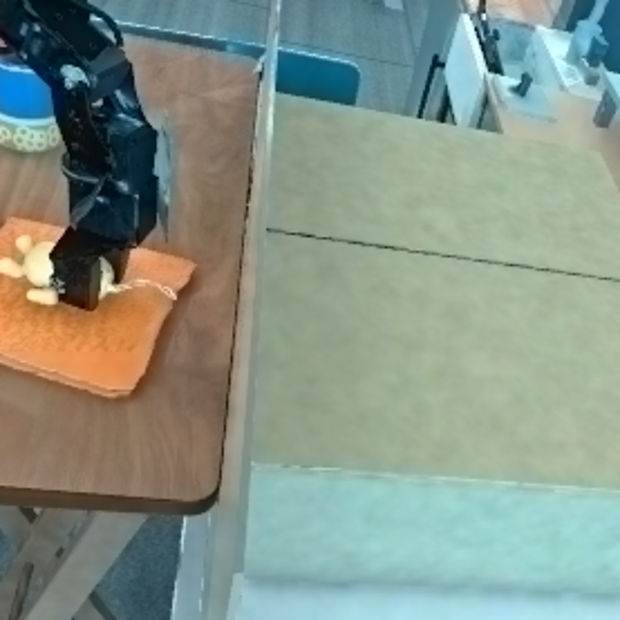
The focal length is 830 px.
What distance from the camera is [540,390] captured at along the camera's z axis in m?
0.615

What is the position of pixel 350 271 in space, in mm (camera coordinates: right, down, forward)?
(36, -31, 688)

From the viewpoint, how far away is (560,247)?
771 millimetres

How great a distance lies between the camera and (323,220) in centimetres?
73.8

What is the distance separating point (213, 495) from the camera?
0.534m

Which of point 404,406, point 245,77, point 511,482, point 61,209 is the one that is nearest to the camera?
point 511,482

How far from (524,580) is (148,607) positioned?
744 mm

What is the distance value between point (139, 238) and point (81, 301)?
7.4cm

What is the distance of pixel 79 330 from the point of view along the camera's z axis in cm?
61.5

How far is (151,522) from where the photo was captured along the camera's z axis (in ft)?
4.345

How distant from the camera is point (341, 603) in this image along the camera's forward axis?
0.610 m

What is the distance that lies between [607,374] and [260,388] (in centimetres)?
28.0

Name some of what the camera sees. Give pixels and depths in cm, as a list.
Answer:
- yellow toy animal [34, 267]: 61.2 cm
- flattened carton [251, 341]: 38.9 cm

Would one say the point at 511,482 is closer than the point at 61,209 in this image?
Yes

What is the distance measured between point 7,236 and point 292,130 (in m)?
0.298

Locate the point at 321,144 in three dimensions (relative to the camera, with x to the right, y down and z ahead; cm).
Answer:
(1.5, -16.4, 83.7)

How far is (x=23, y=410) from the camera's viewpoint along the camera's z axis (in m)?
0.563

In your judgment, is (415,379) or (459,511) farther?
(415,379)
